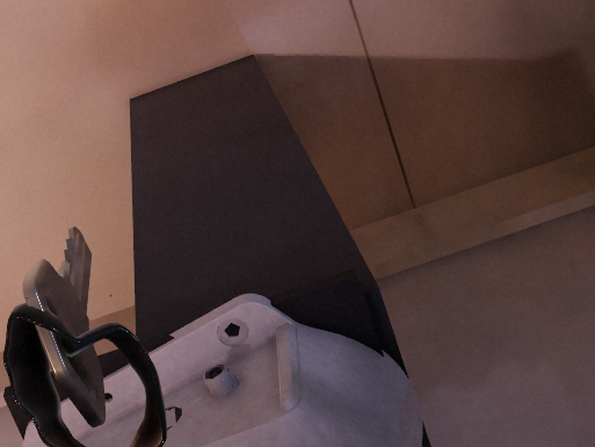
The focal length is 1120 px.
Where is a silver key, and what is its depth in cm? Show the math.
Position in the image: (37, 334)
Endpoints: (33, 422), (150, 357)
Span in pixels = √((150 − 33)² + (422 − 357)²) = 134 px
Physical span ≈ 2.0 cm
Distance from the camera = focal length × physical span ÷ span in pixels = 1120 × 2.0 ÷ 134 = 16.7 cm
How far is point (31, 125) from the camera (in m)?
1.206
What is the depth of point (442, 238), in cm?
115.2
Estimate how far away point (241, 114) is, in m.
0.995
